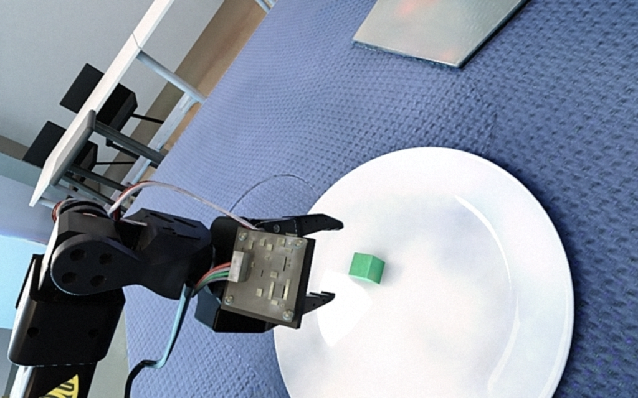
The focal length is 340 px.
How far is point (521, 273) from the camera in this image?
0.724ft

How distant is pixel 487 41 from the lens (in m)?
0.33

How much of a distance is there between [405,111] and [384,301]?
7.82 inches

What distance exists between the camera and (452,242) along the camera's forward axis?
264 millimetres

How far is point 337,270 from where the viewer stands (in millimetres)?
326

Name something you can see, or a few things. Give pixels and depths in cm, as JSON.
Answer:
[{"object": "green cube", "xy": [359, 268], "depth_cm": 28.3}]

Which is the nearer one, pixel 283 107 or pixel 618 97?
pixel 618 97

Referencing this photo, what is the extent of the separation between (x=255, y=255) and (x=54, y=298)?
0.09m

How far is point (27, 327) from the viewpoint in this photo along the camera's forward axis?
0.13 m

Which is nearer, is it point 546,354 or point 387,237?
point 546,354

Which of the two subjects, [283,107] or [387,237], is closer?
[387,237]

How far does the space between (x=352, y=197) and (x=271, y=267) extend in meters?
0.22

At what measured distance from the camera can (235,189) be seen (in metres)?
0.53

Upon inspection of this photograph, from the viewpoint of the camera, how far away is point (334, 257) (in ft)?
1.10

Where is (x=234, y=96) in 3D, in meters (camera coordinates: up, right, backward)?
(0.212, -0.174, -0.698)

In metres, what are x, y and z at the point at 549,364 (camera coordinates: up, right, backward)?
(-0.090, 0.125, -0.184)

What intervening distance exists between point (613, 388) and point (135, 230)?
0.27 meters

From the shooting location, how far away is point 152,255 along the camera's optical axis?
157 mm
